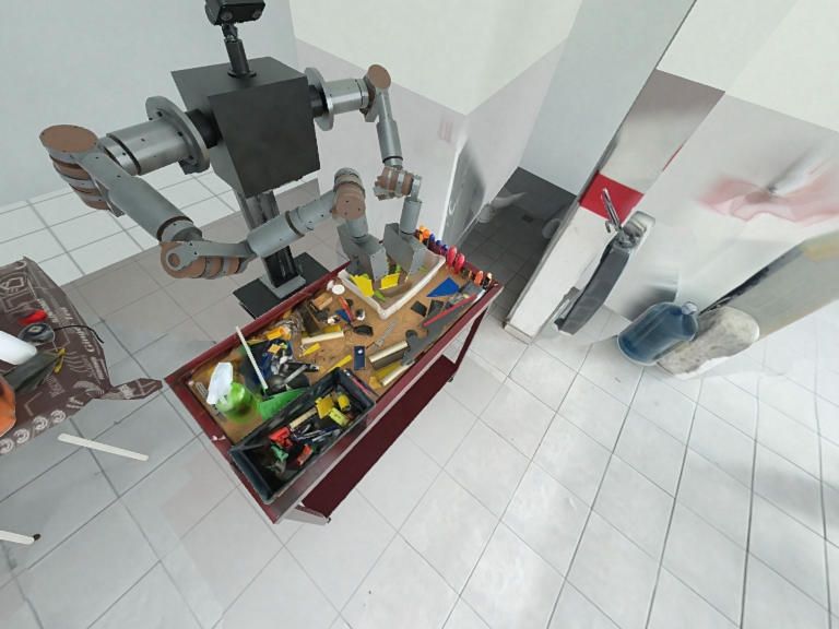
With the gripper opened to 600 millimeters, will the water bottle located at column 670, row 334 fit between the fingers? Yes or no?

Yes

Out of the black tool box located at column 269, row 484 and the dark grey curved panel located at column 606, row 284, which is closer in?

black tool box

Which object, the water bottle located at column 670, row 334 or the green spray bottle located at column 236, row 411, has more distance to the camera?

water bottle

